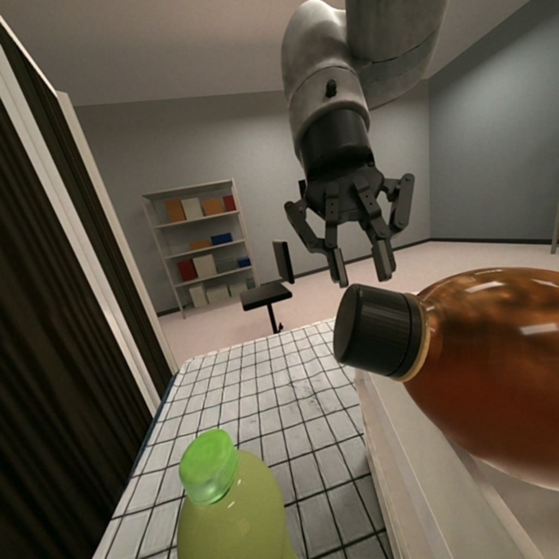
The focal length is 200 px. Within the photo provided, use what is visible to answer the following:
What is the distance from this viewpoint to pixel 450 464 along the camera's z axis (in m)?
0.07

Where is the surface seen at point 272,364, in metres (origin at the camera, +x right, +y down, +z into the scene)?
(-0.019, 0.213, 0.507)

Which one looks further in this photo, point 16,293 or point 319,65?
point 16,293

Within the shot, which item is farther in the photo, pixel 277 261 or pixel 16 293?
pixel 277 261

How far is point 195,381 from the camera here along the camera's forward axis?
508 millimetres

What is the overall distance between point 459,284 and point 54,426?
72.8 cm

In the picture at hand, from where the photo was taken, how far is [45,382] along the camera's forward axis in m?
0.43

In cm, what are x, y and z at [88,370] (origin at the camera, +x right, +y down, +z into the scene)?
(-49.6, 23.8, 52.4)

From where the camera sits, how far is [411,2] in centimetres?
17.4

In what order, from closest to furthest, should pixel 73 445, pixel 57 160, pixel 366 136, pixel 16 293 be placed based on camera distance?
pixel 366 136, pixel 16 293, pixel 73 445, pixel 57 160

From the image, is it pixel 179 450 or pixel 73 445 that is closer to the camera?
pixel 179 450

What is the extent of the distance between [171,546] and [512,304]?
15.83 inches

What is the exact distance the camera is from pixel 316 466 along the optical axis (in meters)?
0.28

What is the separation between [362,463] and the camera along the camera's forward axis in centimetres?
27.5

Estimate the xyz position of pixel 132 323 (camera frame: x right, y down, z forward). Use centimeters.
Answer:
(-55.8, 16.9, 76.7)

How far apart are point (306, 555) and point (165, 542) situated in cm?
16.8

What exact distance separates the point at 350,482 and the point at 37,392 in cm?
61.1

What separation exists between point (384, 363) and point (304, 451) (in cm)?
33.6

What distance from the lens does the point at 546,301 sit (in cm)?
4.9

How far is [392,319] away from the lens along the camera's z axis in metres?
0.06

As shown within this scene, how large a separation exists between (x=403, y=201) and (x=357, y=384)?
209 mm

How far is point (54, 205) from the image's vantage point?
1.767ft

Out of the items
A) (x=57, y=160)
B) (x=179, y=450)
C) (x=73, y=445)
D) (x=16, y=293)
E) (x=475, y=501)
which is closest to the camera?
(x=475, y=501)
